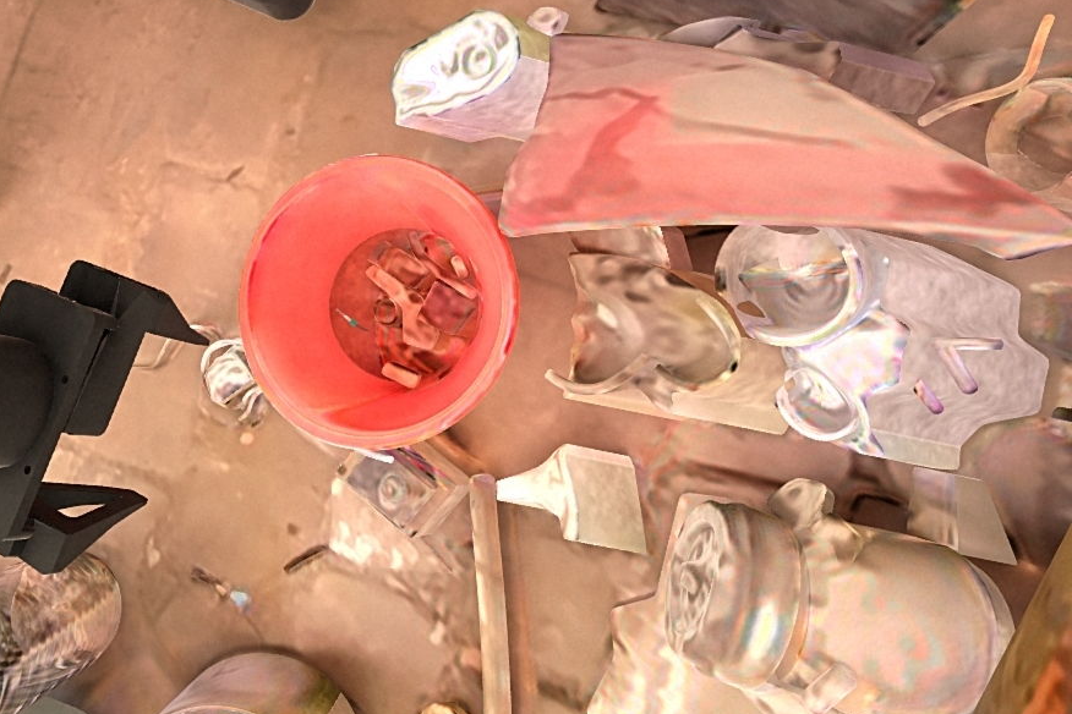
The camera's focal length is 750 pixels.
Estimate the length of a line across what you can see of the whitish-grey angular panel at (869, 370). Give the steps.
Actual size: about 14.6 cm
Opposite edges: (851, 451), (901, 238)
Size in the image = sqrt((901 - 851)^2 + (451 - 238)^2) = 219 px
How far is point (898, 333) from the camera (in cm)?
44.3
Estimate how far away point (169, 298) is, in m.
0.357
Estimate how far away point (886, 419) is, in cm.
47.5
